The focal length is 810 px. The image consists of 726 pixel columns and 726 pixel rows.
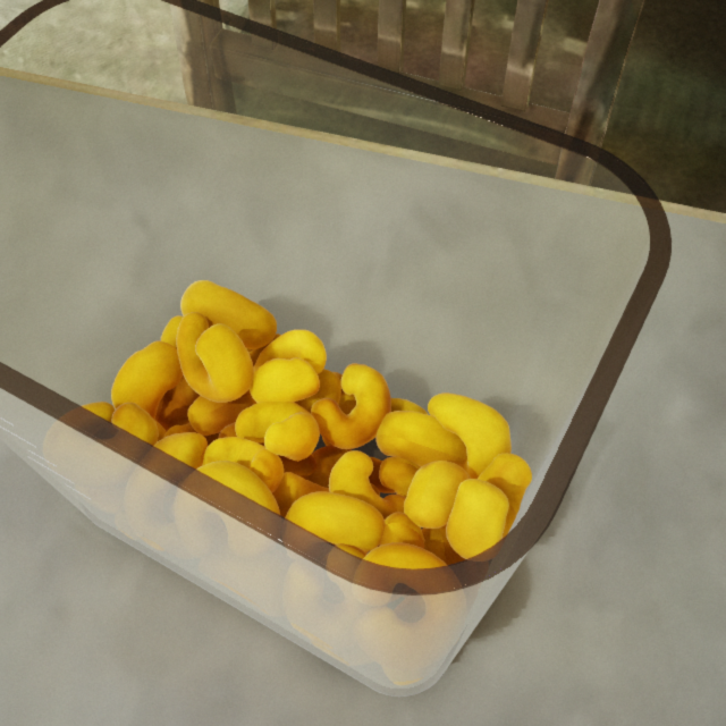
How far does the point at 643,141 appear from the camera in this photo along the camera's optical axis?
1.40 m

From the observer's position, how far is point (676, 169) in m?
1.36

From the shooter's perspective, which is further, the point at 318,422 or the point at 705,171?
the point at 705,171

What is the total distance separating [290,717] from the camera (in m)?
0.25

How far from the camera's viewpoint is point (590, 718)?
25.1cm

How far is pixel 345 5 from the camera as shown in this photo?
5.245ft

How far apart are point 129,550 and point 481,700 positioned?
12.8 cm

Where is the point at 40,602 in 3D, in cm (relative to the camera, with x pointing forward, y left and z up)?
(27.3, 10.9, -8.1)

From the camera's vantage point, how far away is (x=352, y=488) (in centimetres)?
25.2

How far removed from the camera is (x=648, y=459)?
0.965 ft

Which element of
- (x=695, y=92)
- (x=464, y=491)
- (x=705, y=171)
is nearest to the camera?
(x=464, y=491)

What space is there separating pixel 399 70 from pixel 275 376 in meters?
0.55

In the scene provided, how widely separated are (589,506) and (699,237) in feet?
0.44

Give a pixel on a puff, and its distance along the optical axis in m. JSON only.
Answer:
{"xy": [212, 359], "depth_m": 0.256}

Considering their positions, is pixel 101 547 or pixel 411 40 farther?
pixel 411 40

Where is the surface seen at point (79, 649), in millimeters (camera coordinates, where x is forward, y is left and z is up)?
(265, 93, -94)

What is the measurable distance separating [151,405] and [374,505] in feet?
0.29

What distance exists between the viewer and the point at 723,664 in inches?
10.18
